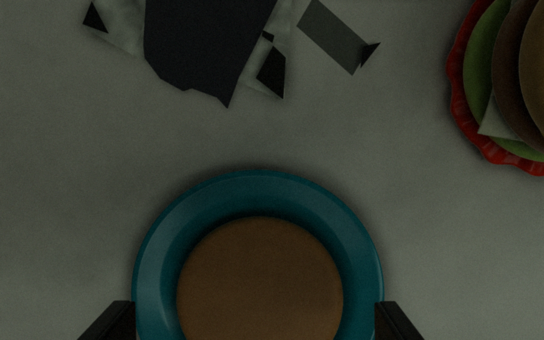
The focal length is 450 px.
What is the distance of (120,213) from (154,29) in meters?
0.076

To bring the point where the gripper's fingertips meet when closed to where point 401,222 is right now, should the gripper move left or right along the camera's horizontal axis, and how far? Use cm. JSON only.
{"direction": "right", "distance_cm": 5.9}

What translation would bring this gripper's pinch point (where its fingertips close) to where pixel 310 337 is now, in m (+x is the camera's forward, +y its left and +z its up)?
(0.021, -0.020, -0.013)

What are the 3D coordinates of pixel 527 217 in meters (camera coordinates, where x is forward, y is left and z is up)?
(0.186, -0.106, -0.019)

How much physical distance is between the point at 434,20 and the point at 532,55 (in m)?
0.055

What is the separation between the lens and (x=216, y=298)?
0.571 ft

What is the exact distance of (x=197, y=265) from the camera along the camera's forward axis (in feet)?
0.569

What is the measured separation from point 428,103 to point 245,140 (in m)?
0.076

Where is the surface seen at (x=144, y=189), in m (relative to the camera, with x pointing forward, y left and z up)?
(0.185, 0.052, -0.008)

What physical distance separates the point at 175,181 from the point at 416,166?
0.325 ft

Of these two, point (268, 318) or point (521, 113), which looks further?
point (268, 318)

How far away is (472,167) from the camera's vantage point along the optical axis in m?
0.184

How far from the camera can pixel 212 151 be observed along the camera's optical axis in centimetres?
18.4

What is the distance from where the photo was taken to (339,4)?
0.180m

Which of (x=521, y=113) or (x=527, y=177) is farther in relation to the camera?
(x=527, y=177)

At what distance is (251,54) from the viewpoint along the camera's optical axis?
0.180 metres

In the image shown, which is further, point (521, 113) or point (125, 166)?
point (125, 166)

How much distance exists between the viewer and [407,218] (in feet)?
0.610

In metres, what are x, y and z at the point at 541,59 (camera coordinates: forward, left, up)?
(0.130, -0.078, 0.032)

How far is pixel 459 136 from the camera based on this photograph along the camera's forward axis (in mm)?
183

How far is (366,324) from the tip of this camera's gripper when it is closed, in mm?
51

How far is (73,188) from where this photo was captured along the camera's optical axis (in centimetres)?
18.5

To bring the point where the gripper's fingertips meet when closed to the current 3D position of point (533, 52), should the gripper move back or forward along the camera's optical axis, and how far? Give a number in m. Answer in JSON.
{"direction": "back", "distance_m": 0.022}

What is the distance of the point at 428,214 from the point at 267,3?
0.352 feet

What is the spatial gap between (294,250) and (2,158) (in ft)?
0.408
